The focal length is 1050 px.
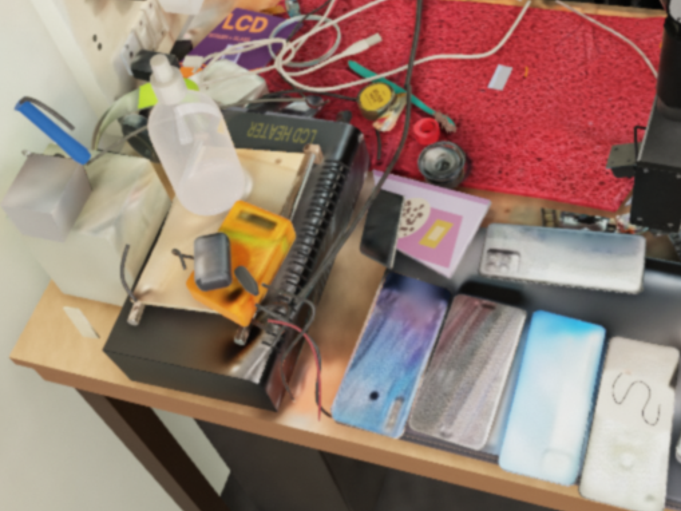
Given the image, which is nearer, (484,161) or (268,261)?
(268,261)

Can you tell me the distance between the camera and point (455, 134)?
1.30 metres

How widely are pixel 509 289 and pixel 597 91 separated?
313 millimetres

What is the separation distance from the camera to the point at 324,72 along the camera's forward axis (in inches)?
55.04

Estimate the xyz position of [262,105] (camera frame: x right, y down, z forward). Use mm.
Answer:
(-99, -191, 1357)

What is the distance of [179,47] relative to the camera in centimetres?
147.5

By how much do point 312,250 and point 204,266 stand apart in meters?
0.14

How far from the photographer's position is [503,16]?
1.39m

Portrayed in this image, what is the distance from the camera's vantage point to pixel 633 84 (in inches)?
50.65

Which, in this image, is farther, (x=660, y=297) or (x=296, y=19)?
(x=296, y=19)

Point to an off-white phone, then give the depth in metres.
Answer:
(638, 463), 0.991 metres

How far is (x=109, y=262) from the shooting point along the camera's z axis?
116.2 cm

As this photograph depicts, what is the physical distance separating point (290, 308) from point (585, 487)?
1.164 ft

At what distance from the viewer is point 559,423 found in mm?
1028

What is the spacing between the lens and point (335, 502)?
1677 millimetres

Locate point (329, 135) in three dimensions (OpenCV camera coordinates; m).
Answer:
(-0.013, -0.139, 1.239)

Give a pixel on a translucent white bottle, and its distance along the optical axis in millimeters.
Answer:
[200,161], 1093 millimeters

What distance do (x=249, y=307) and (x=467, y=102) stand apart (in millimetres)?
429

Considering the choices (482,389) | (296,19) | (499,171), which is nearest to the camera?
(482,389)

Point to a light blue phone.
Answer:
(550, 420)
